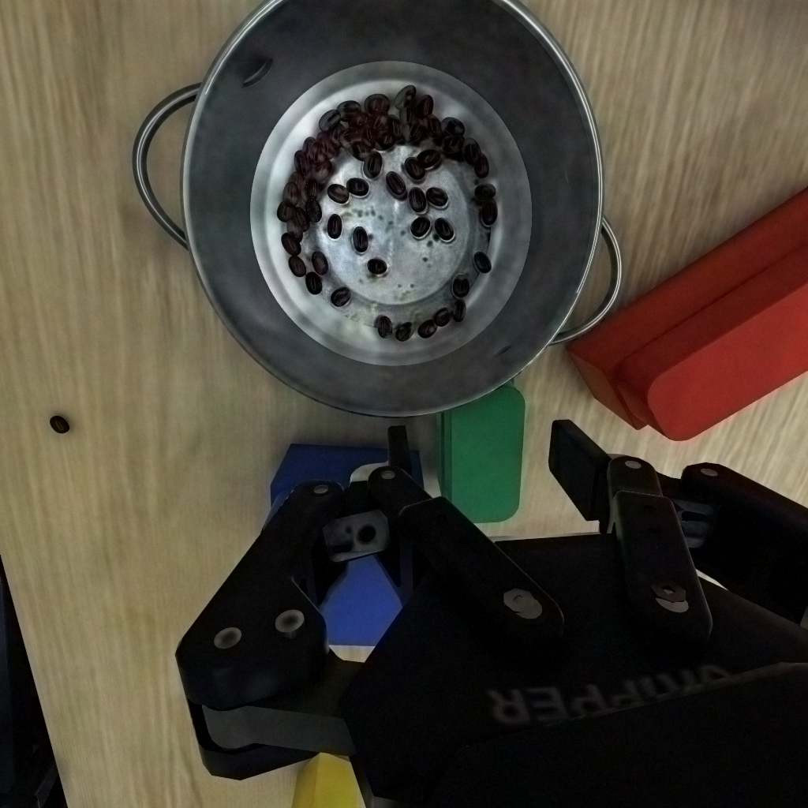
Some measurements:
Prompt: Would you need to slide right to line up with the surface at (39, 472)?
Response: no

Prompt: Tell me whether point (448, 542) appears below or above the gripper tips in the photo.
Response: Point (448, 542) appears below the gripper tips in the photo.

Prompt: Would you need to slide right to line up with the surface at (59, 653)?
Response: no

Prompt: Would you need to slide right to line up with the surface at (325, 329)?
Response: no

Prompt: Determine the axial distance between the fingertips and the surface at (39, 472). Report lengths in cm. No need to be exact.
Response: 4 cm ahead.

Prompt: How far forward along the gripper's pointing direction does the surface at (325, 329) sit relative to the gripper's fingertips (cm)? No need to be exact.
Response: The surface at (325, 329) is 3 cm ahead.

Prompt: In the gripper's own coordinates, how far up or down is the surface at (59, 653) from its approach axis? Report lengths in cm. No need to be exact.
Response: Shift 15 cm down.

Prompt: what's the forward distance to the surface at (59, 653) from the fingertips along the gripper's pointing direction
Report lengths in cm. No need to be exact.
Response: 4 cm along the approach axis.

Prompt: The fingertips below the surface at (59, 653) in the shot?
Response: No.

